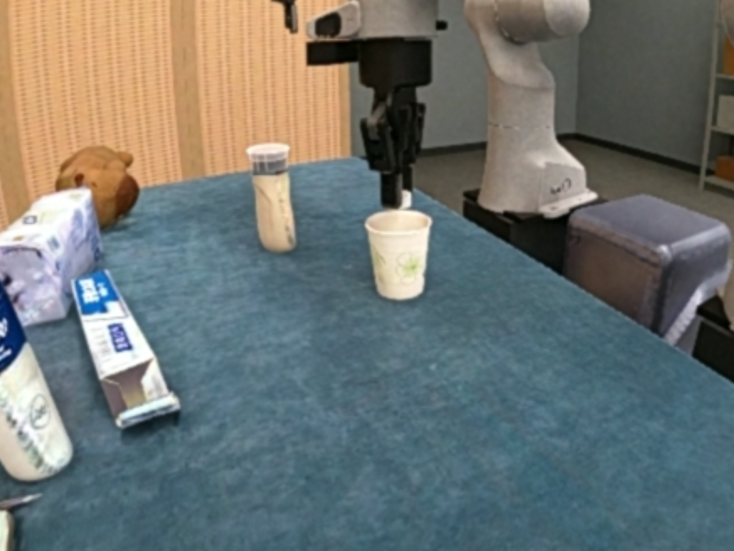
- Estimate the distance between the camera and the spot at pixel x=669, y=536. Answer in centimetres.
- 25.9cm
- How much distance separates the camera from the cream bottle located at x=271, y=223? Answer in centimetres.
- 68.9cm
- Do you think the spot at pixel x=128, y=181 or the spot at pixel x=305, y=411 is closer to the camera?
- the spot at pixel x=305, y=411
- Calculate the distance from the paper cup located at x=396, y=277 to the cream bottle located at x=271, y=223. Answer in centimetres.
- 21.9cm
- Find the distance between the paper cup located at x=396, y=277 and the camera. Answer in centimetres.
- 56.1cm
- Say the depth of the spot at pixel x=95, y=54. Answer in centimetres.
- 107.4cm
